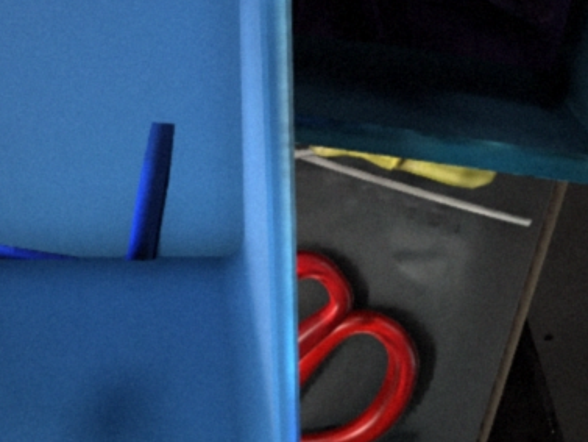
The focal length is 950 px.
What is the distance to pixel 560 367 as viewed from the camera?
1034 mm

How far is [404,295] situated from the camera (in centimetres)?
42.7

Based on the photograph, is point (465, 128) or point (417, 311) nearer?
point (465, 128)

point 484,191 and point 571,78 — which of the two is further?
point 484,191

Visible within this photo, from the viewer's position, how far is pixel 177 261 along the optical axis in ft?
0.732

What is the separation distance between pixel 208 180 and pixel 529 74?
0.577 feet

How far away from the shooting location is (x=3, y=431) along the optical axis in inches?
6.83

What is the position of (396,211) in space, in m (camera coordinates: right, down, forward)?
(0.043, -0.004, 0.406)

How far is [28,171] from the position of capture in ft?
0.693

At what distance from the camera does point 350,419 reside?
1.515 feet

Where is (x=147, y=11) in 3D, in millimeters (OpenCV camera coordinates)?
(-30, -43, 192)

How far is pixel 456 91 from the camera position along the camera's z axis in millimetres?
319

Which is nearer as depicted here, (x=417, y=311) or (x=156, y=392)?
(x=156, y=392)

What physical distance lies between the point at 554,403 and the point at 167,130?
930mm

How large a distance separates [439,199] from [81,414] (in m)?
0.248

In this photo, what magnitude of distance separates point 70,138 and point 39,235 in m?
0.027

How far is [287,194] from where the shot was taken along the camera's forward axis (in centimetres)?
14.0

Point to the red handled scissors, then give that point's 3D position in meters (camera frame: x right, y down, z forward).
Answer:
[325, 333], at (0.013, 0.049, 0.418)
